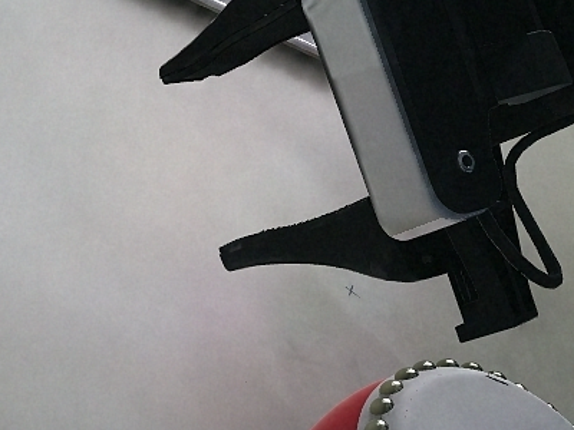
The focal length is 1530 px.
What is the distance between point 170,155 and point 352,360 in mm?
136

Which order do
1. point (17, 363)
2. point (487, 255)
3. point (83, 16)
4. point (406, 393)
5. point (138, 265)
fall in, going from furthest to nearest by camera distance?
point (83, 16)
point (138, 265)
point (17, 363)
point (406, 393)
point (487, 255)

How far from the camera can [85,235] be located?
0.676 m

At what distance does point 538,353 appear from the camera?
805 millimetres

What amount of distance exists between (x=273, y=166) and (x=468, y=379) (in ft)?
0.837

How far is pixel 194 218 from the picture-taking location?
727 millimetres

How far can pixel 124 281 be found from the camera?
0.669 m

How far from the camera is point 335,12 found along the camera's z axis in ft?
1.288

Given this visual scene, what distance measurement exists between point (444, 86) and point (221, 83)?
439 mm

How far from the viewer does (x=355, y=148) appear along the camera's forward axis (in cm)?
40.0

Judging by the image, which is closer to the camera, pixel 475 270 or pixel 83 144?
pixel 475 270

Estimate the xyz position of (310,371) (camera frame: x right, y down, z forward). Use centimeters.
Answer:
(1.1, 7.1, 69.5)

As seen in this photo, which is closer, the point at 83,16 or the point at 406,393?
the point at 406,393

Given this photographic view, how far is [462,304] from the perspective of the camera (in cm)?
47.7

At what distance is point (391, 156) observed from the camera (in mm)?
389

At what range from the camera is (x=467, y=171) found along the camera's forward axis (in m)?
0.383

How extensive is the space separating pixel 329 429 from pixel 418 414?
0.034 metres

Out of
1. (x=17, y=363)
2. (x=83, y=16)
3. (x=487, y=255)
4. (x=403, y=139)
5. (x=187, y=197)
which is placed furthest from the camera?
(x=83, y=16)

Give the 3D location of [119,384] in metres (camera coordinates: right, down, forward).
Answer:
(-0.069, 0.070, 0.624)

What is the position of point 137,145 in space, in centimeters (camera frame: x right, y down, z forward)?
(-7.3, -3.4, 74.2)

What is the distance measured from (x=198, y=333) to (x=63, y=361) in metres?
0.077

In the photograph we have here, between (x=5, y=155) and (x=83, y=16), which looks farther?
(x=83, y=16)

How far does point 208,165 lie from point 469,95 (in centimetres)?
37.8
